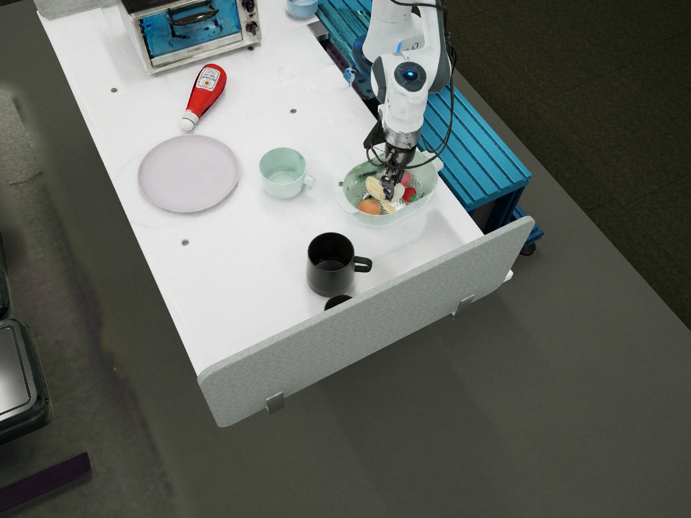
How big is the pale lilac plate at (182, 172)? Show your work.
Physical size ≈ 27.4 cm
Edge pixels: (138, 183), (238, 163)
Size in the image = √((238 - 138)² + (183 - 163)²) = 102 px
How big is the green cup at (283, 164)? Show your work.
Physical size ≈ 13.7 cm
Edge pixels: (277, 147), (294, 195)
Size in the image = √((294 - 277)² + (195 - 147)²) = 51 px
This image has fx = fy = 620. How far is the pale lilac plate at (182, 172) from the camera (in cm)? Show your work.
Depth = focal length · physical size / size in the image = 620 · 27.4 / 102 = 166.5 cm
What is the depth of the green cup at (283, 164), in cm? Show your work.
Depth = focal length · physical size / size in the image = 620 · 13.7 / 51 = 166.5 cm
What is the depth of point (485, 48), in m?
2.89
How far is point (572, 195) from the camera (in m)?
2.47
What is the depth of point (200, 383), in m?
1.10
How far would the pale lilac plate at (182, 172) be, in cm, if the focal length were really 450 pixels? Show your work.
Depth = focal length · physical size / size in the image = 450 · 27.4 / 102 = 120.9 cm
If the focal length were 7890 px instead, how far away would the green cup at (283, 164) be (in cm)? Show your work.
Depth = focal length · physical size / size in the image = 7890 · 13.7 / 51 = 2119.5 cm
